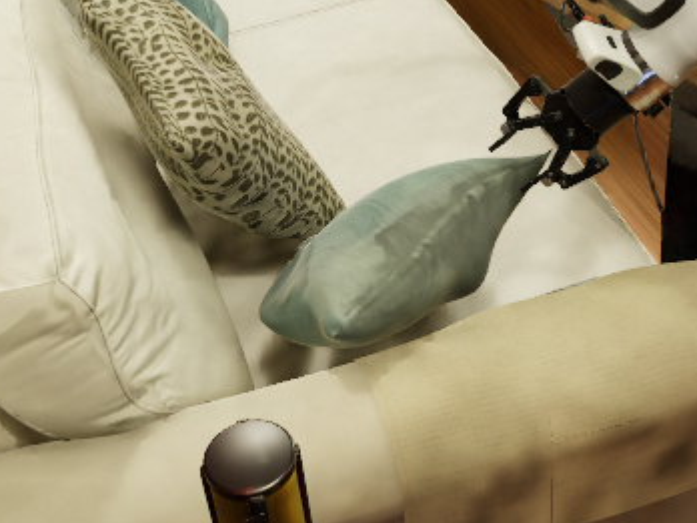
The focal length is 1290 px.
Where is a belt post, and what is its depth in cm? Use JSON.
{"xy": [251, 473], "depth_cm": 91.5}
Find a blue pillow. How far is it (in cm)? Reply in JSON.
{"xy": [425, 241], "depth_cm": 152.4}
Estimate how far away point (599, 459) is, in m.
1.481
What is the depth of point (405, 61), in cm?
223.8
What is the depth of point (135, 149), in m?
1.949
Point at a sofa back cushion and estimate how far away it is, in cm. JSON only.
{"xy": [41, 181], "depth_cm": 148.0}
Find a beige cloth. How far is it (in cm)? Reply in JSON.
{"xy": [633, 345], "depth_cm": 146.9}
